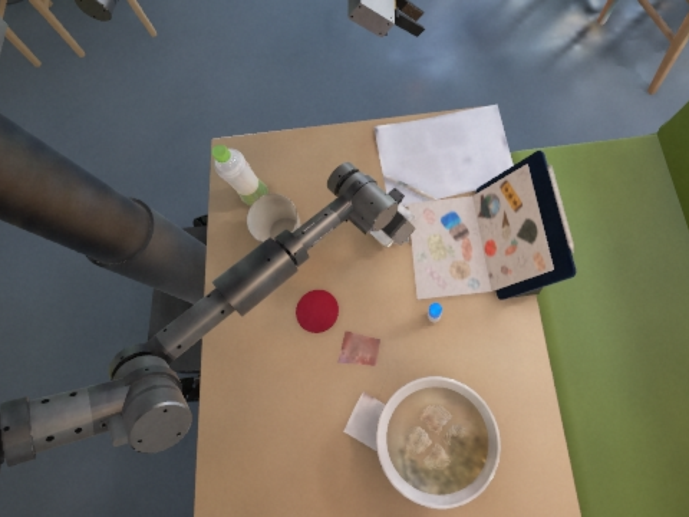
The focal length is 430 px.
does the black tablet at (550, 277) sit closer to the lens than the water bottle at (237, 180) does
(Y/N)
Y
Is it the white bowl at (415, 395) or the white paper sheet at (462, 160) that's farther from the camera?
the white paper sheet
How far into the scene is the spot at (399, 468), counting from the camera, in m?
The depth is 0.739 m.
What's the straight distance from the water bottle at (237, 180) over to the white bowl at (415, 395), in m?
Roughly 0.554 m in a straight line.
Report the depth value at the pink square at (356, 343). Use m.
That's 0.892 m.
